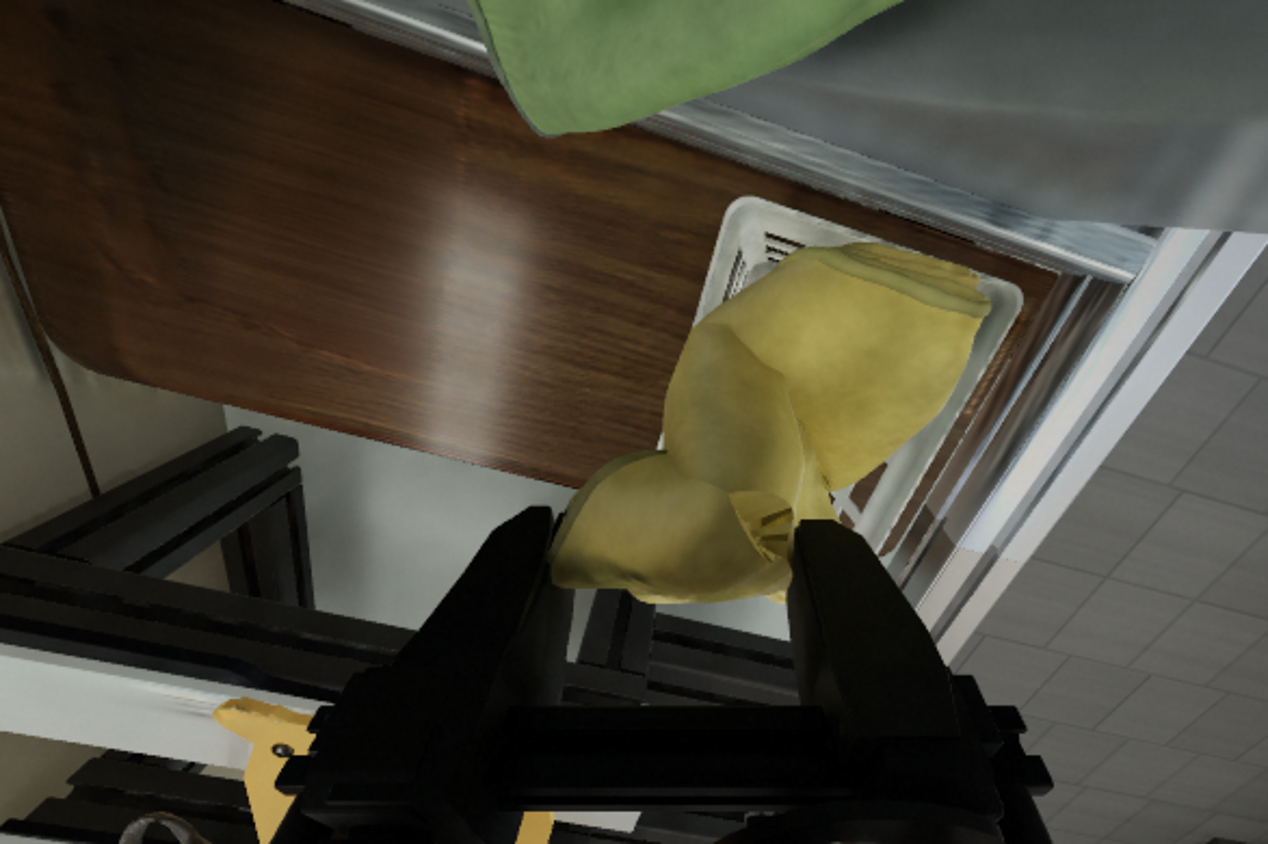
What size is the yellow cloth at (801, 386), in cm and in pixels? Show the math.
Actual span ≈ 7.5 cm
Opposite edges: (633, 594), (912, 251)
Span in the image = √((912 - 633)² + (594 - 251)²) = 442 px
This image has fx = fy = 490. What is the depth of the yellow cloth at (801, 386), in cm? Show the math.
Depth = focal length × actual span / span in the image = 490 × 7.5 / 442 = 8.3 cm
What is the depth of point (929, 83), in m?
0.083
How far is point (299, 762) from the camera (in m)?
0.064
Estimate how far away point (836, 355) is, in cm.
9.3
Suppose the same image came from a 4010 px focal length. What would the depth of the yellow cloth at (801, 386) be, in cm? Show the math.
Depth = focal length × actual span / span in the image = 4010 × 7.5 / 442 = 68.0 cm
